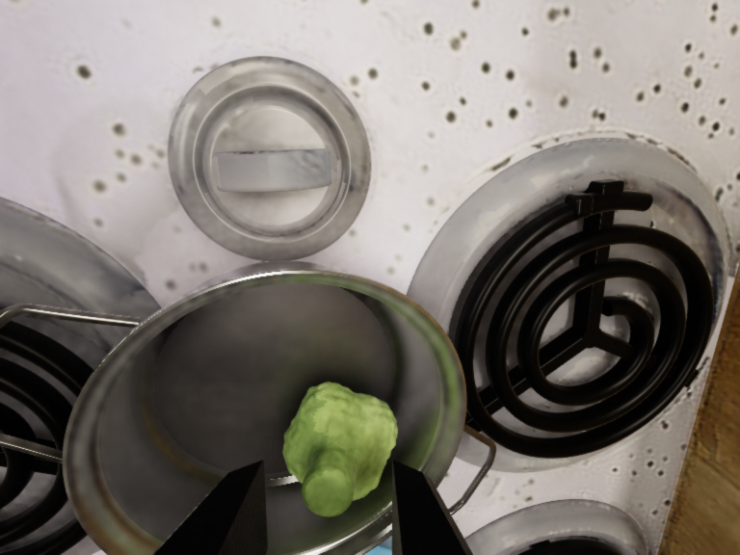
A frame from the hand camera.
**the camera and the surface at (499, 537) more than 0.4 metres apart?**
no

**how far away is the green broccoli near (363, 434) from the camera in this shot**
0.122 metres

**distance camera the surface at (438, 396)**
0.123 metres

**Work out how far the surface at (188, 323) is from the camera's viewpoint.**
0.117 metres

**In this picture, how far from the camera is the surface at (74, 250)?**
0.109 metres

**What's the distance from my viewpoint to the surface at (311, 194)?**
0.110 metres

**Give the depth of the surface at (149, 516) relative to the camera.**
0.111 metres

